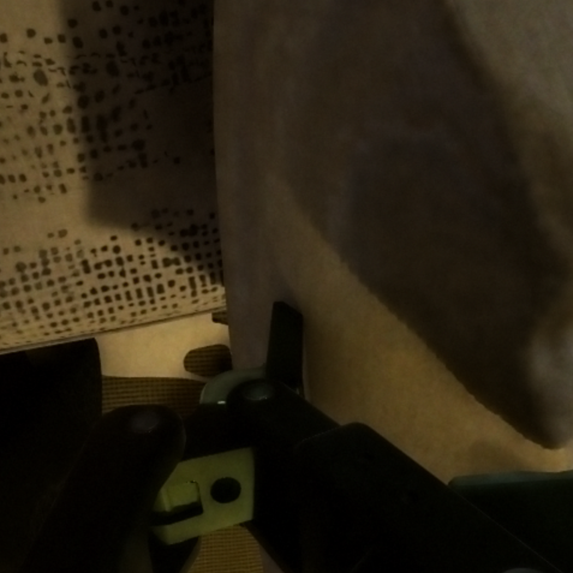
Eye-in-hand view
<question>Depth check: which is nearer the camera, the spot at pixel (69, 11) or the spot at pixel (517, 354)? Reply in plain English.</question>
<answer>The spot at pixel (517, 354) is closer.</answer>
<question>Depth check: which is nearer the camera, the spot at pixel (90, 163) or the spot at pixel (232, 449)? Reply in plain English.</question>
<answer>The spot at pixel (232, 449) is closer.</answer>
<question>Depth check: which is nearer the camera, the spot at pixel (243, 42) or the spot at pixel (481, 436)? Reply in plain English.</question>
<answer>The spot at pixel (481, 436) is closer.</answer>
